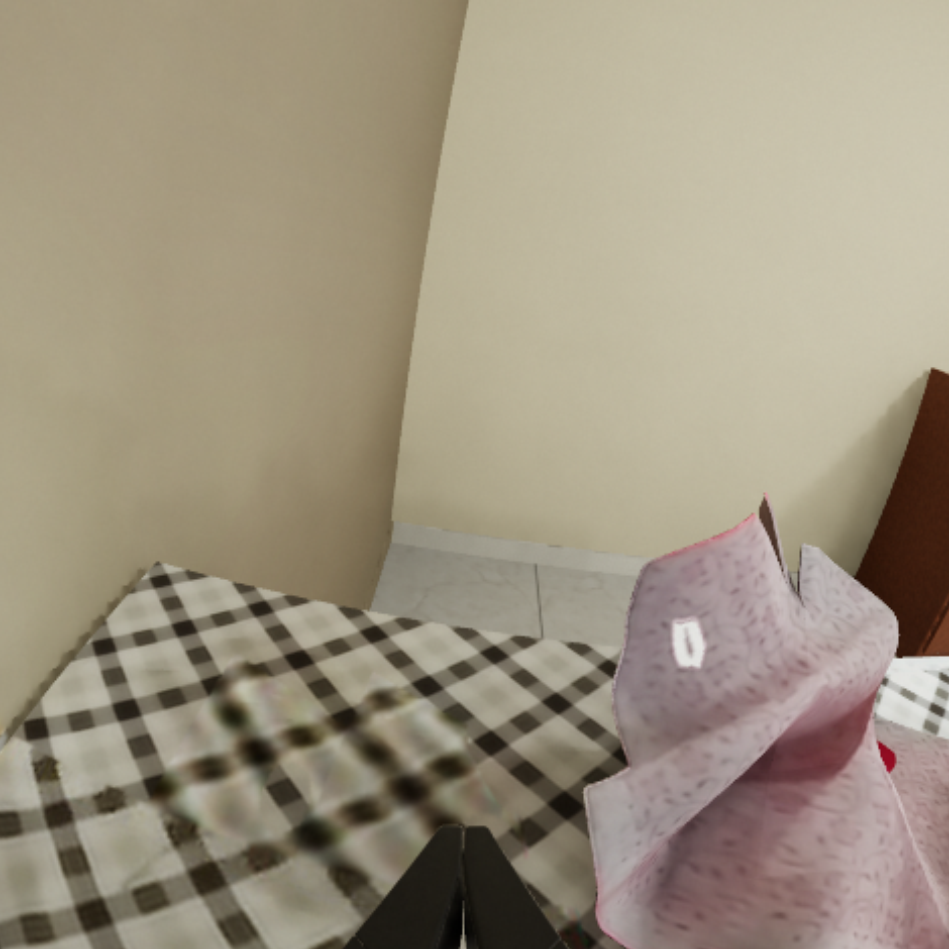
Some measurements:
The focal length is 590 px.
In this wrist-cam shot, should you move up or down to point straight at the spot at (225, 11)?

up

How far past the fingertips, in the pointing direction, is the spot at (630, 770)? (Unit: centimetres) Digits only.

3.4

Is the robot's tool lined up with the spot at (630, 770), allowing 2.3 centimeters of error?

no

